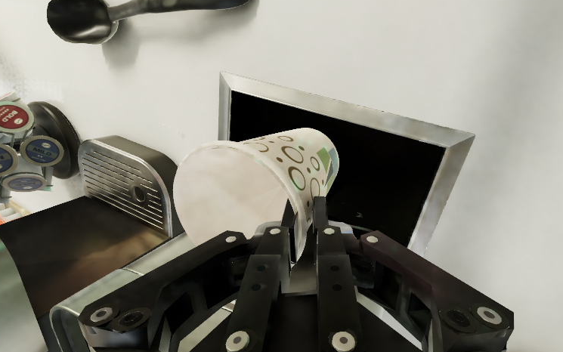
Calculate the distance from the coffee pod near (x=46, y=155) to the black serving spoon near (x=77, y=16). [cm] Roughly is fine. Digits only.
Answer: 23
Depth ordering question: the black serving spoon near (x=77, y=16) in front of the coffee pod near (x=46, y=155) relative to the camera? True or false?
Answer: true
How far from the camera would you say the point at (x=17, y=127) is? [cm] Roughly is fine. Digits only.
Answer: 48
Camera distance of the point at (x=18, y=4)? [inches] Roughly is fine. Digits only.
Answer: 20
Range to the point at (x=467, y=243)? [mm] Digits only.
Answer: 266
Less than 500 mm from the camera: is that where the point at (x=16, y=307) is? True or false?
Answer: true
